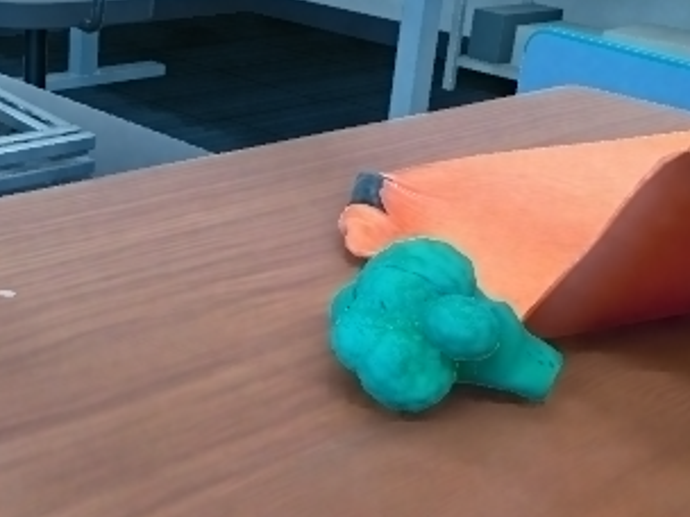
Which of these two is further from the camera: the spot at x=10, y=157, the spot at x=389, y=511?

the spot at x=10, y=157

Guess how far the green toy broccoli located at x=393, y=341 is from the lens.

approx. 0.287 metres

Depth to the spot at x=532, y=452, please.

approx. 0.285 metres

